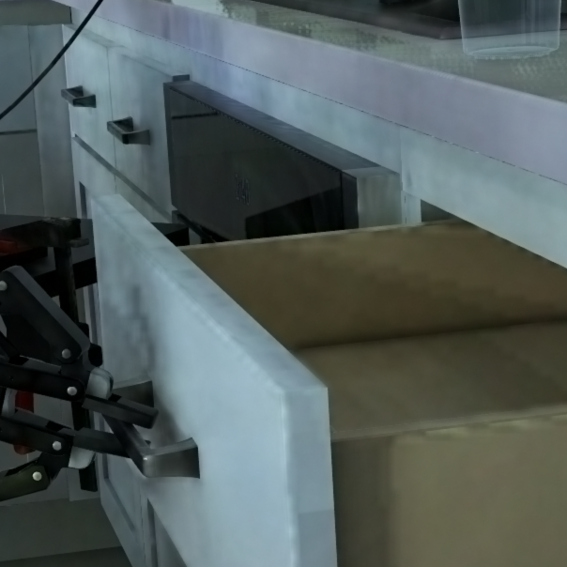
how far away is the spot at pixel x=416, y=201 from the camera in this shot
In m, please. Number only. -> 1.30
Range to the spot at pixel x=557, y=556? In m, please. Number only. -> 0.82
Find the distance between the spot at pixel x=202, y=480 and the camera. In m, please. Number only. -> 0.94
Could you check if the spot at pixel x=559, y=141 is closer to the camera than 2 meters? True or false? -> True
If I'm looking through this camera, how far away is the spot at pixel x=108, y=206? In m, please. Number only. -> 1.22
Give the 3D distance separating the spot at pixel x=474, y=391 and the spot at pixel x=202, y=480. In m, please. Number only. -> 0.24
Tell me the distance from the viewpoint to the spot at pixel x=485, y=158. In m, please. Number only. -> 1.15
